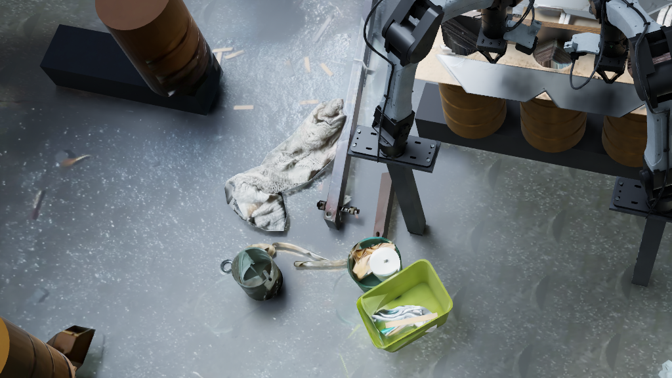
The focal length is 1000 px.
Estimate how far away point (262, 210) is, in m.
2.93
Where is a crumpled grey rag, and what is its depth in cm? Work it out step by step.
Position in the image: (302, 153)
Edges: (240, 217), (345, 130)
Apparent size = √((345 - 240)² + (217 - 130)²) = 136 px
Real size ≈ 39.9 cm
Distance = focal length · real size / apparent size = 1000 · 39.9 / 136 = 293.4 cm
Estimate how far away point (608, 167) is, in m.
2.77
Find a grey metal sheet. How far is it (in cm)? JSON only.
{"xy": [598, 100], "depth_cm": 234.8}
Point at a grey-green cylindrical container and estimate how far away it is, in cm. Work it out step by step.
Position in the image: (250, 262)
Edges: (240, 251), (274, 296)
Apparent size = √((274 - 240)² + (296 - 251)²) = 56 px
Real size ≈ 16.7 cm
Distance = focal length · real size / apparent size = 1000 · 16.7 / 56 = 298.2 cm
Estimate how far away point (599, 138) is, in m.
2.73
